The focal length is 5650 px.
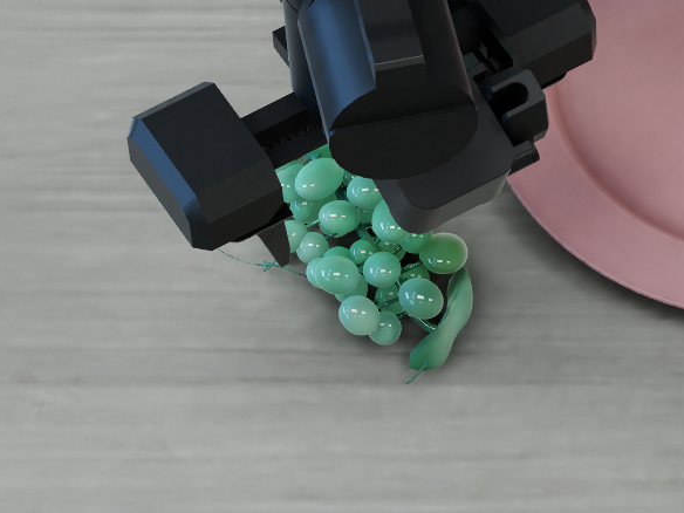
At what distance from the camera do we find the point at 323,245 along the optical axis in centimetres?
238.9

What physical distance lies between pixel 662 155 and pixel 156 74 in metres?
0.222

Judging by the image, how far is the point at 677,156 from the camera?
7.921 feet

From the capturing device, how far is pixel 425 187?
7.149 ft

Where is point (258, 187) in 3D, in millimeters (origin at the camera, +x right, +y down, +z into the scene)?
(-33, -27, 2209)

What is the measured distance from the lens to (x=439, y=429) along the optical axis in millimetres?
2361

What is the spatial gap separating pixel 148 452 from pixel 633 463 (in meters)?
0.202

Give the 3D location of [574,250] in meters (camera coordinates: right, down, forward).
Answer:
(0.098, -0.003, 2.384)

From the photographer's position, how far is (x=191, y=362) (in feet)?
7.800

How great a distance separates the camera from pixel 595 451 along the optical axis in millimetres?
2356

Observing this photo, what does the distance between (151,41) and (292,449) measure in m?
0.207

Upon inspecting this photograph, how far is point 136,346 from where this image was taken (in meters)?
2.381

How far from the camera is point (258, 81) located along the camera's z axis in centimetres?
244.3

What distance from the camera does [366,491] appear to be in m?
2.348

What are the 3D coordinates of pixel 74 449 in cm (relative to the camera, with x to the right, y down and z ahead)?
(-11.1, 8.0, 235.8)
